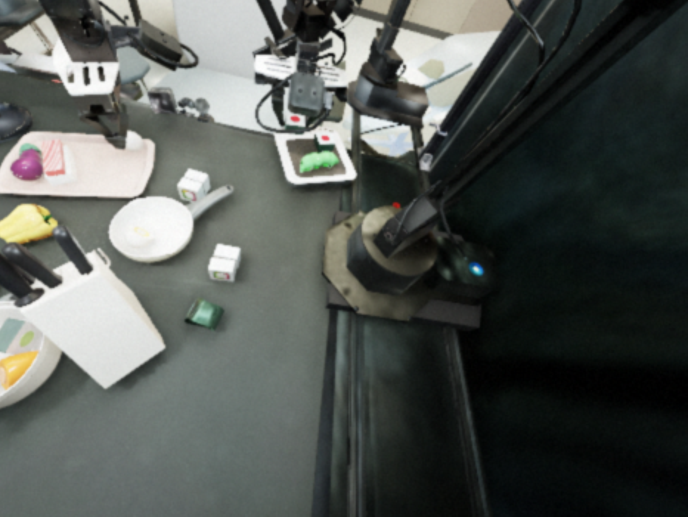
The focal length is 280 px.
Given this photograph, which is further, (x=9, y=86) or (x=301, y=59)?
(x=9, y=86)

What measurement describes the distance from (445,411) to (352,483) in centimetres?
17.5

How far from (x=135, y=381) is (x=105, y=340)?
83 millimetres

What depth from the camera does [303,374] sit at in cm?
41.5

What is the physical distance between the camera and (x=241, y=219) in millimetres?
498

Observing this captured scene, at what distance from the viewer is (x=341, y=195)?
0.597 m

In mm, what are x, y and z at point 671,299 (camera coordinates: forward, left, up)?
(290, -289, -33)

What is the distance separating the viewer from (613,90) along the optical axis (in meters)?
0.356

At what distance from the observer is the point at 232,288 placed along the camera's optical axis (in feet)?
1.433

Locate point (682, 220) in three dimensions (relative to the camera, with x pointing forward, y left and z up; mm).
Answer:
(332, -348, 44)

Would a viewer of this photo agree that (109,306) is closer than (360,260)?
Yes

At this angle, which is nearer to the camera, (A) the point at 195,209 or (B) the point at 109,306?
(B) the point at 109,306

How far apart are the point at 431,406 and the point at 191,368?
0.355 m

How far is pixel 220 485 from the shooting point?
1.095 feet

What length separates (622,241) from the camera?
1.168 feet

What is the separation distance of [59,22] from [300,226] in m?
0.401

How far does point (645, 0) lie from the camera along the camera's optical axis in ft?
0.547
